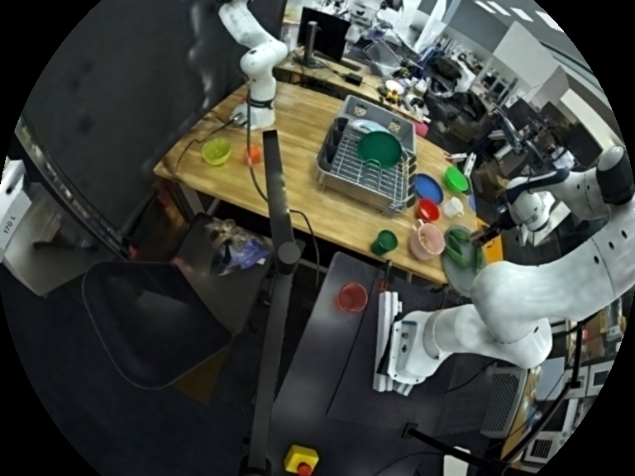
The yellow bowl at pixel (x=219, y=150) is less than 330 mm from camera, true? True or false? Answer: false
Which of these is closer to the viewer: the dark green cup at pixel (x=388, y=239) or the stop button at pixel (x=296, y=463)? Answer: stop button
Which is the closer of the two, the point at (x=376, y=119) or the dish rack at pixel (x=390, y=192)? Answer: dish rack at pixel (x=390, y=192)
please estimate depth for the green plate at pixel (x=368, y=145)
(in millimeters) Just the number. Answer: 833
